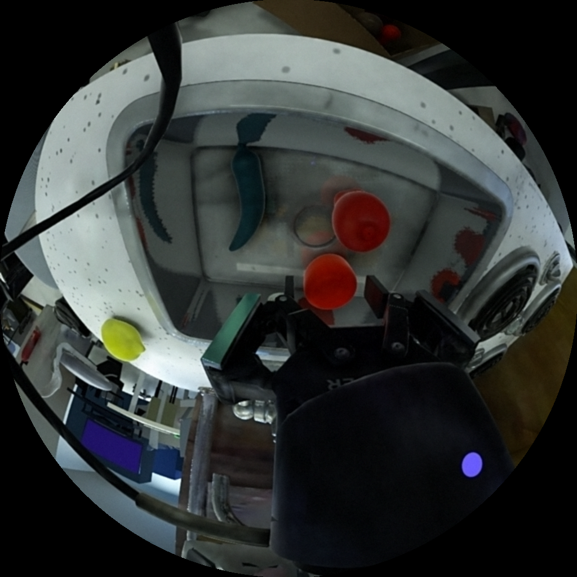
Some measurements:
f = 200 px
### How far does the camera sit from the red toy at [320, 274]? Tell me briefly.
The red toy at [320, 274] lies at roughly 0.152 metres from the camera.

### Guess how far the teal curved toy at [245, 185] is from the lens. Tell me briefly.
The camera sees the teal curved toy at [245, 185] at a depth of 0.118 metres.

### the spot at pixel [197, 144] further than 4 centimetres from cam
yes

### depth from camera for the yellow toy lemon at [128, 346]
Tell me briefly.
The distance from the camera to the yellow toy lemon at [128, 346] is 0.130 metres.

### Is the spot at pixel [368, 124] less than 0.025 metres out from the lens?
no

